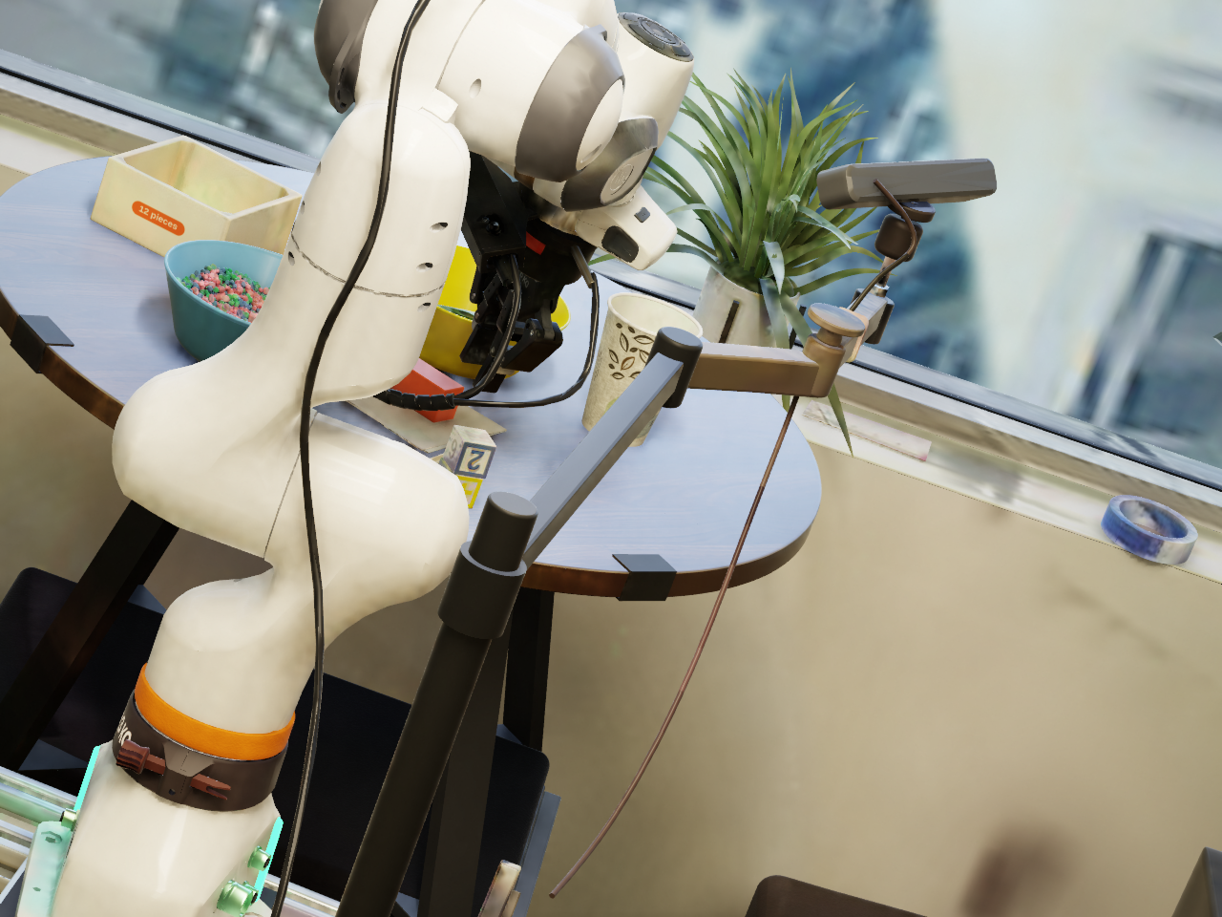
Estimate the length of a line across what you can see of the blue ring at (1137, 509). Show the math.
True size ≈ 9.9 cm
Edge pixels: (1105, 511), (1192, 548)
Size in the image = sqrt((1192 - 1105)^2 + (548 - 511)^2) = 95 px
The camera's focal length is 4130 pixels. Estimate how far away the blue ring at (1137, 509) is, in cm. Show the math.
Depth = focal length * true size / size in the image = 4130 * 9.9 / 95 = 430.4 cm
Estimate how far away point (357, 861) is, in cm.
255.1
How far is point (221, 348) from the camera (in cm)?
341.2
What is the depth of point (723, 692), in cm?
445.5
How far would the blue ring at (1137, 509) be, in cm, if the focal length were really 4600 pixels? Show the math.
Depth = focal length * true size / size in the image = 4600 * 9.9 / 95 = 479.4 cm
